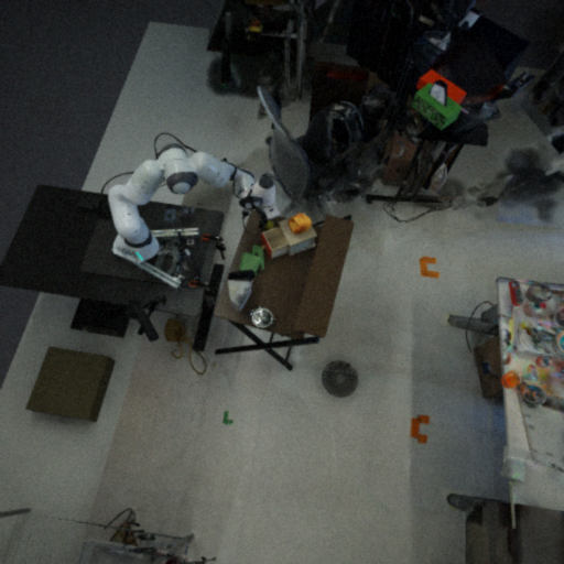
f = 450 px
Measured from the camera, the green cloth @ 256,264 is 2.3m away.
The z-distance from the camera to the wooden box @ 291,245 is 2.2m.
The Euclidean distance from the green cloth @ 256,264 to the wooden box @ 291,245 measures 0.2m.
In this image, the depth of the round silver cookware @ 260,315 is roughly 2.1m.
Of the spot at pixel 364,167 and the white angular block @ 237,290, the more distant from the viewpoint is the spot at pixel 364,167.
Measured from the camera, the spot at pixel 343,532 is 2.4m away.
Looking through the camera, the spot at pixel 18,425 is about 2.6m away.
